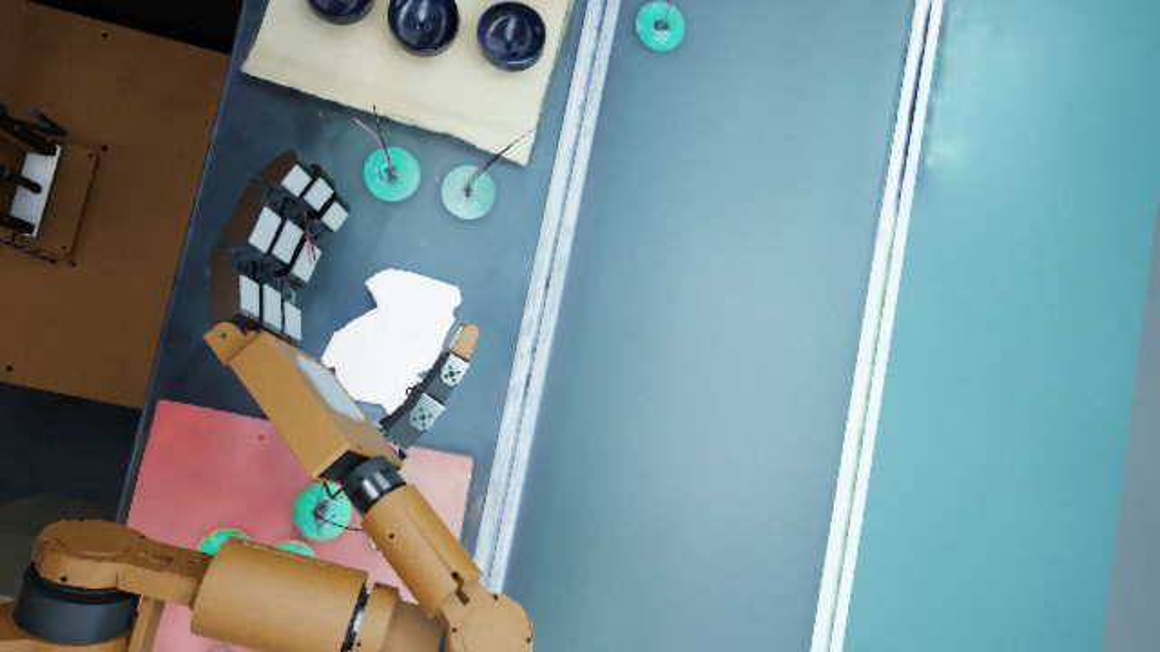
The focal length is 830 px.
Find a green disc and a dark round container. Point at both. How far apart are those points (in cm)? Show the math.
Green disc: pixel (464, 198), depth: about 91.5 cm
Dark round container: pixel (497, 46), depth: about 92.9 cm
Gap in the image plane: about 17.6 cm
Depth gap = 92.9 - 91.5 = 1.4 cm
Straight-line distance = sqrt(gap in the image plane^2 + depth gap^2) = sqrt(17.6^2 + 1.4^2) = 17.7 cm
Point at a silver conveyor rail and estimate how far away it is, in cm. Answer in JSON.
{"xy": [537, 335], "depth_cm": 92.8}
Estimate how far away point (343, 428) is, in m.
0.627
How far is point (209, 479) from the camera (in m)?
0.848
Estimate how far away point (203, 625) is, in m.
0.583
